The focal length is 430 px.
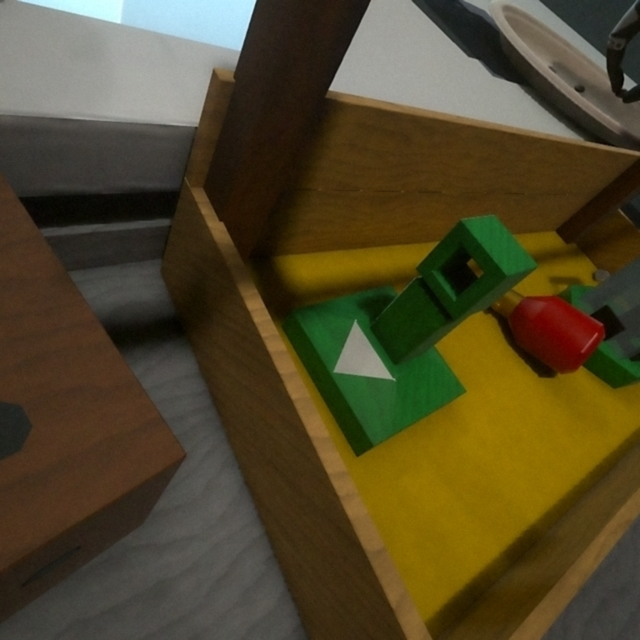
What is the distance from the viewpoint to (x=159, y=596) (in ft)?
0.35

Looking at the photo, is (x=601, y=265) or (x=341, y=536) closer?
(x=341, y=536)

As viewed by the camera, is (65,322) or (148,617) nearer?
(65,322)

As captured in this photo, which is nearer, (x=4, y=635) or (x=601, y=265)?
(x=4, y=635)

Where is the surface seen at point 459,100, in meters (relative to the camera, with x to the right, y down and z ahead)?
(0.080, -0.126, 0.248)

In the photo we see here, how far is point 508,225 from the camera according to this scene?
0.28 m

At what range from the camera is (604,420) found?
219 millimetres

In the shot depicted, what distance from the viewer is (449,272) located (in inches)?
5.09

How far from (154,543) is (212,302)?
0.220ft

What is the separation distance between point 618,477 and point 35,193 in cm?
23.3

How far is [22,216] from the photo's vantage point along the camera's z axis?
0.269 feet

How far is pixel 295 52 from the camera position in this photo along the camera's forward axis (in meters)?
0.09

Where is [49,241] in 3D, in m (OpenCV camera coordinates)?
(-0.082, -0.024, 0.132)

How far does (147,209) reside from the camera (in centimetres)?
15.4

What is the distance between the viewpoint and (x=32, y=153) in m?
0.11

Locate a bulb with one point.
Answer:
(563,343)

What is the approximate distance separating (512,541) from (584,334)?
0.10 metres

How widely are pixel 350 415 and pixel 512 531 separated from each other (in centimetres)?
7.5
